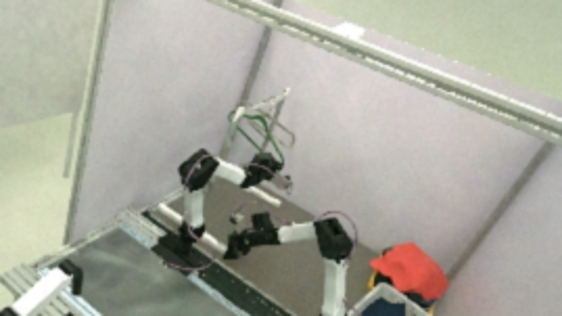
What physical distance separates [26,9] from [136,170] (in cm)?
114.8

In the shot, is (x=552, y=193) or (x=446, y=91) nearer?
(x=446, y=91)

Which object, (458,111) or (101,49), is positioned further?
(458,111)

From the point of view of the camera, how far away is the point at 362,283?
6.384ft

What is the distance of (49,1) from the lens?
2132 mm

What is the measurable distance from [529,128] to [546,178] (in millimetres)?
934

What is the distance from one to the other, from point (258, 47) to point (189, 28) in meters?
0.654

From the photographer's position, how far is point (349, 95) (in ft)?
6.742

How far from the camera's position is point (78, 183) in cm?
140.6

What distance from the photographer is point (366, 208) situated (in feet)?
7.121

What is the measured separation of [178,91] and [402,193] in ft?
3.622

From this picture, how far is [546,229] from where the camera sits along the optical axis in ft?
4.575

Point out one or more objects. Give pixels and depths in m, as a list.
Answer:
- red garment (414, 266): 1.902 m

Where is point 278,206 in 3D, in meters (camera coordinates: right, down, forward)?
(-0.024, 0.243, 2.233)

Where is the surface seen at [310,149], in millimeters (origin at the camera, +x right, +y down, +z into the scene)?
(128, -42, 2200)

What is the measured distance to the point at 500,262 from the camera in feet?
5.278

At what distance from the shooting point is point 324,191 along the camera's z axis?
87.81 inches

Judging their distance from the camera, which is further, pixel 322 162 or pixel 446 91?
pixel 322 162
